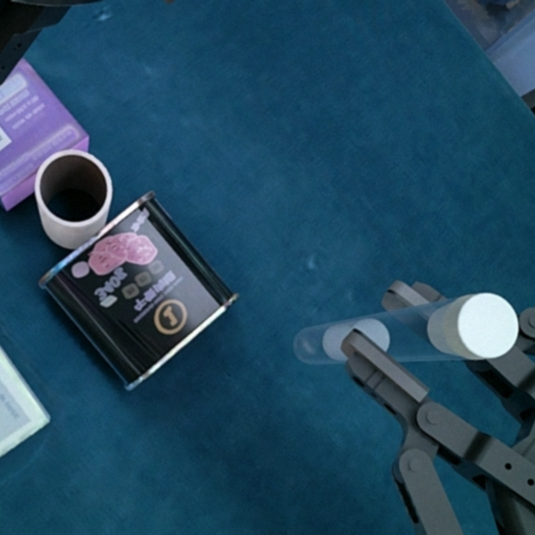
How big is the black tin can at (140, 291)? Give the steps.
Actual span ≈ 9.2 cm
Edge pixels: (93, 235), (185, 345)
Span in pixels = √((185 - 93)² + (345 - 235)²) = 143 px
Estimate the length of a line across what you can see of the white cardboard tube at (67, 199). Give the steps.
Actual span ≈ 4.3 cm
Edge pixels: (36, 199), (110, 199)
Span in pixels = 110 - 36 = 74 px
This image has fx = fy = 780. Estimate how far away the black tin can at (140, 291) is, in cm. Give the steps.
Depth = focal length × actual span / span in pixels = 780 × 9.2 / 143 = 50.2 cm
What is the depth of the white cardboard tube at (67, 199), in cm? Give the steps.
Depth = focal length × actual span / span in pixels = 780 × 4.3 / 74 = 45.3 cm
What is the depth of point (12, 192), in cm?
50.7
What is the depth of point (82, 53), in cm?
56.8
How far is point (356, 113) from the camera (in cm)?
60.0
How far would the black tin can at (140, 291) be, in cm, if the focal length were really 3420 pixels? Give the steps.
Depth = focal length × actual span / span in pixels = 3420 × 9.2 / 143 = 220.0 cm
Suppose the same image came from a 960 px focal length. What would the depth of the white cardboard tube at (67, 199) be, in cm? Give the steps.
Depth = focal length × actual span / span in pixels = 960 × 4.3 / 74 = 55.8 cm
